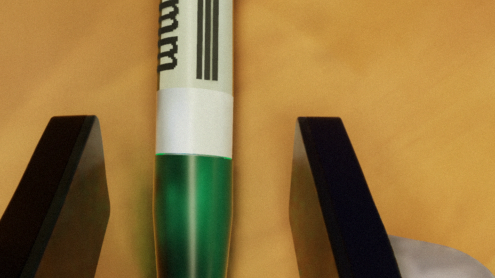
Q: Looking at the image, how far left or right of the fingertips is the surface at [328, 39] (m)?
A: right by 0.031
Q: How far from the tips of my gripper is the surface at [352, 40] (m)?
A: 0.069
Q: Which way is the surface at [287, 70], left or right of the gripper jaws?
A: right
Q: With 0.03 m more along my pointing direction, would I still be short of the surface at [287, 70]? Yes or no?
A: Yes
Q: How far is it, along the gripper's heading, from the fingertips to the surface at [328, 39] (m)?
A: 0.057
